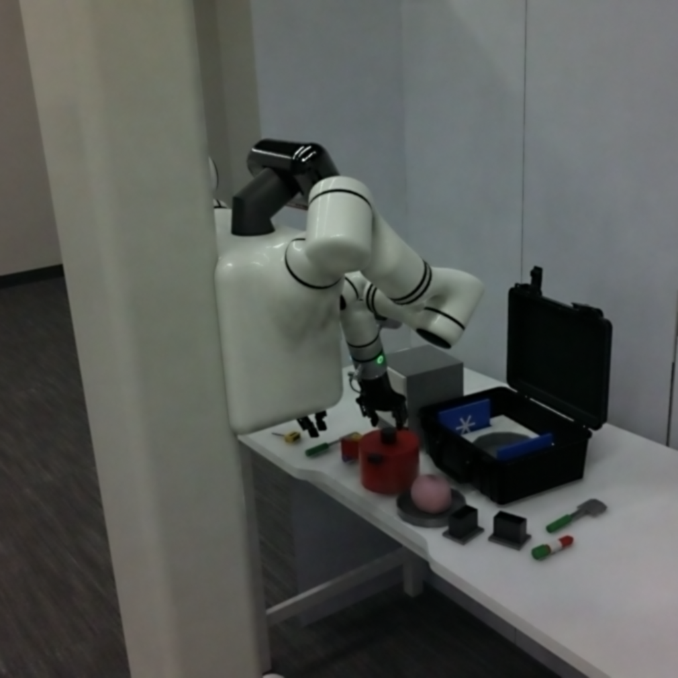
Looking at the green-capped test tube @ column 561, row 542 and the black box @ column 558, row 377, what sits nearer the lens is the green-capped test tube.
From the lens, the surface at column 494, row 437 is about 1.77 meters away.
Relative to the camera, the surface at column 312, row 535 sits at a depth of 2.40 meters.
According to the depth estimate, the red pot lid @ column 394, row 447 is 1.65 meters from the camera.
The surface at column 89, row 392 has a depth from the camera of 1.31 meters.
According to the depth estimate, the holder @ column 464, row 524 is 1.48 meters from the camera.
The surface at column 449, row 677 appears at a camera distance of 2.24 meters.
